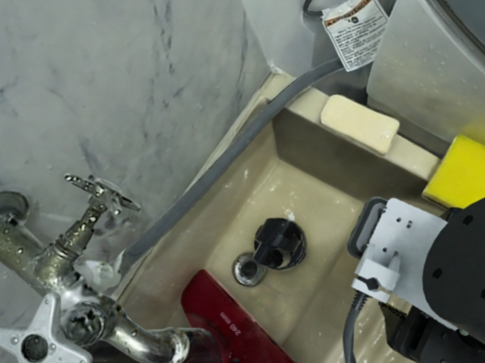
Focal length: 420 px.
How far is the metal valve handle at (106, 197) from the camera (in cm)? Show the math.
Physical size ≈ 4.8 cm
Opposite edges: (64, 176), (132, 210)
Size in the image = √((132 − 64)² + (210 − 176)²) = 76 px
Depth = focal length × physical size ÷ size in the image = 420 × 4.8 ÷ 76 = 26.5 cm
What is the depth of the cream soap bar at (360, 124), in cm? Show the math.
Physical size ≈ 8.7 cm
Opposite edges: (324, 106), (392, 140)
Size in the image = √((392 − 324)² + (140 − 106)²) = 76 px
Depth = focal length × physical size ÷ size in the image = 420 × 8.7 ÷ 76 = 48.1 cm
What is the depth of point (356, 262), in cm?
61.5
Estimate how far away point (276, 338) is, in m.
0.67
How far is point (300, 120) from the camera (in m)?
0.53
